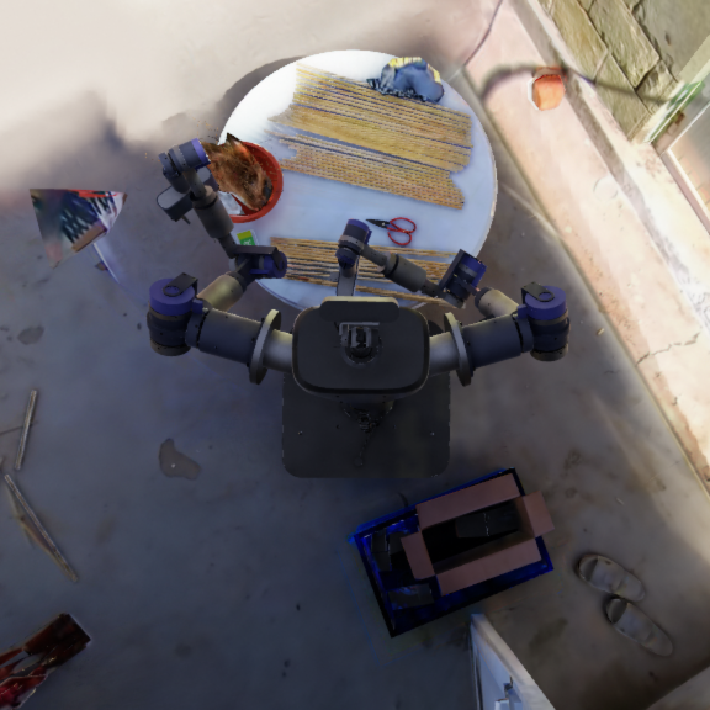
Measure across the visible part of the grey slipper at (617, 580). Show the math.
Physical size ≈ 29.2 cm
Opposite edges: (578, 561), (644, 594)
Apparent size = sqrt((644 - 578)^2 + (594 - 561)^2) = 74 px
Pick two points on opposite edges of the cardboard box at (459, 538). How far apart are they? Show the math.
Physical size ≈ 52.4 cm
Opposite edges: (407, 558), (547, 507)
Apparent size = sqrt((547 - 407)^2 + (558 - 507)^2) = 149 px
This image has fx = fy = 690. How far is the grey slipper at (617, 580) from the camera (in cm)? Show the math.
Distance = focal length * physical size / apparent size = 690 * 29.2 / 74 = 272.3 cm
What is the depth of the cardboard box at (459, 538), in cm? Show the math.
Distance = focal length * physical size / apparent size = 690 * 52.4 / 149 = 242.7 cm
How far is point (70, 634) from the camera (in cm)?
253.0
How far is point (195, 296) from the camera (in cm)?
158.4
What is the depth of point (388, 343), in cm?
149.2
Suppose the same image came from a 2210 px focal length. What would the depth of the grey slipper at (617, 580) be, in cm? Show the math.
Distance = focal length * physical size / apparent size = 2210 * 29.2 / 74 = 872.1 cm
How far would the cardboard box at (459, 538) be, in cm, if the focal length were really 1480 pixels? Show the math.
Distance = focal length * physical size / apparent size = 1480 * 52.4 / 149 = 520.5 cm
